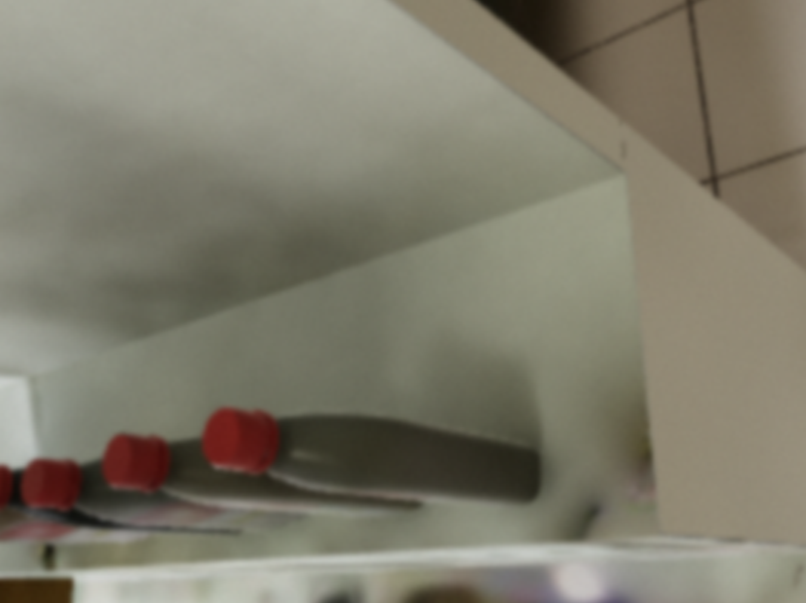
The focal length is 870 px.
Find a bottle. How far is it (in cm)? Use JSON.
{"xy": [430, 460], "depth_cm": 59.6}
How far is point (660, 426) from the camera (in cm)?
66.8
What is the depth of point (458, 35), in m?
0.548
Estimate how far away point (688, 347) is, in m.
0.741
